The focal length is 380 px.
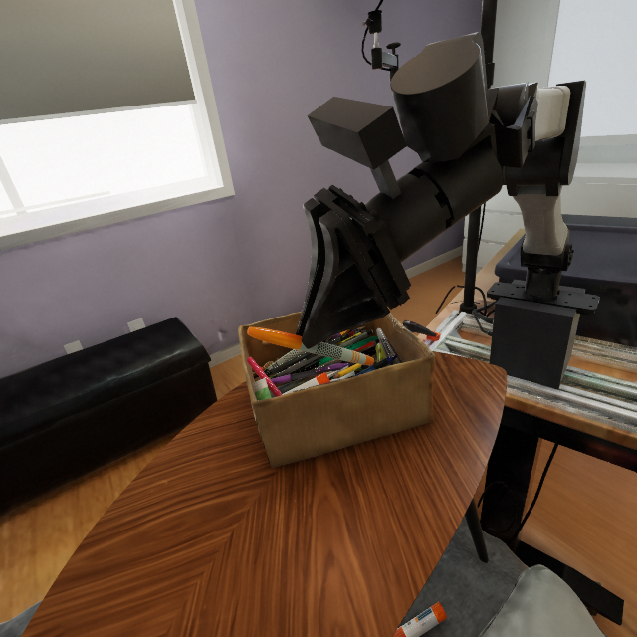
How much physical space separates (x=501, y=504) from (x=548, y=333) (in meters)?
0.547

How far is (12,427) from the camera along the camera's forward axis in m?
1.473

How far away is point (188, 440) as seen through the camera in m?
0.548

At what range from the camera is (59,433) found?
1577 millimetres

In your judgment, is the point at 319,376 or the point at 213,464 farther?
the point at 319,376

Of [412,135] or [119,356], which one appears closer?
[412,135]

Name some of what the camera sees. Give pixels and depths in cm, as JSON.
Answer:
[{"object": "glue stick", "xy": [426, 617], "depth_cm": 68.2}, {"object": "purple gripped pen", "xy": [285, 379], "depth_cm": 56.9}]

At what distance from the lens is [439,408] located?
21.42 inches

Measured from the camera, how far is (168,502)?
1.506 feet

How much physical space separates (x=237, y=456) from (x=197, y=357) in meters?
1.390

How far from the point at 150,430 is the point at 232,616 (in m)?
1.668

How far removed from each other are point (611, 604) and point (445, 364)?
3.056ft

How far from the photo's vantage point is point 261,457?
1.652ft

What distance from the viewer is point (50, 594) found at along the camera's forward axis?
0.379 meters

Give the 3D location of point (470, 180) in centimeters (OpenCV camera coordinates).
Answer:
(11.4, -10.4, 29.0)

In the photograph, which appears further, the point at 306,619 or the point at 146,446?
the point at 146,446

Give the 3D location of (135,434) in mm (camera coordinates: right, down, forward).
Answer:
(-848, 538, 1785)

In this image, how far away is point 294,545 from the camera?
393mm
